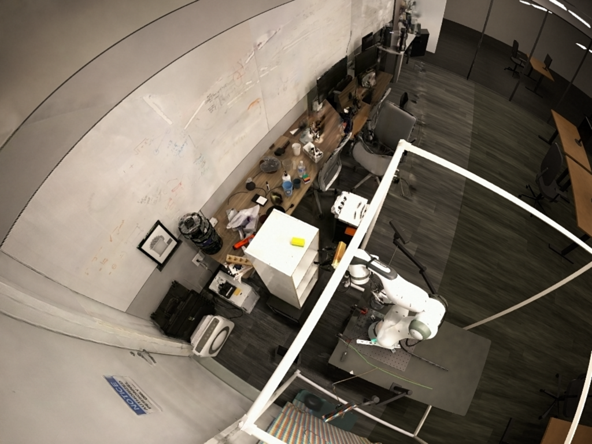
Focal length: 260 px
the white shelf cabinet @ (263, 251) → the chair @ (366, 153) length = 206 cm
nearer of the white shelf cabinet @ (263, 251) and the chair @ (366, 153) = The white shelf cabinet
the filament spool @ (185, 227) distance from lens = 183 cm
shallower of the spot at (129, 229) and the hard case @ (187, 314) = The spot at (129, 229)
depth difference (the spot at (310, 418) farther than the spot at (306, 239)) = 35 cm
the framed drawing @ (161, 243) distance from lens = 184 cm
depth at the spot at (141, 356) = 147 cm
